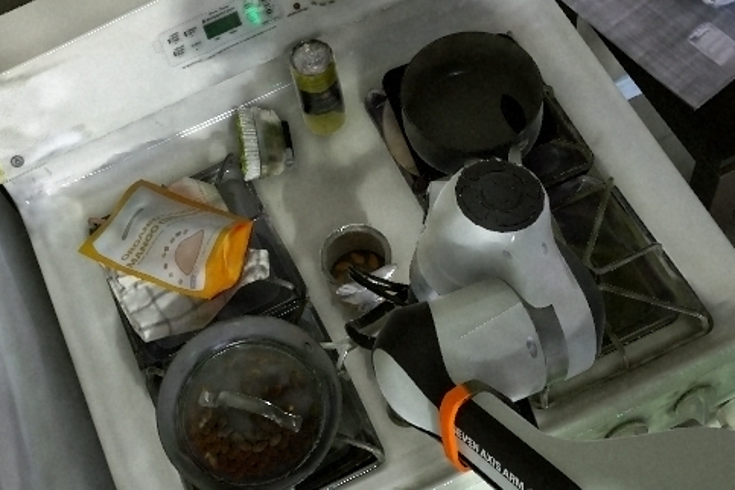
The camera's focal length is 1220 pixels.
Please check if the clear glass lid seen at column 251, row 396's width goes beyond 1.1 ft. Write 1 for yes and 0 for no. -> 0
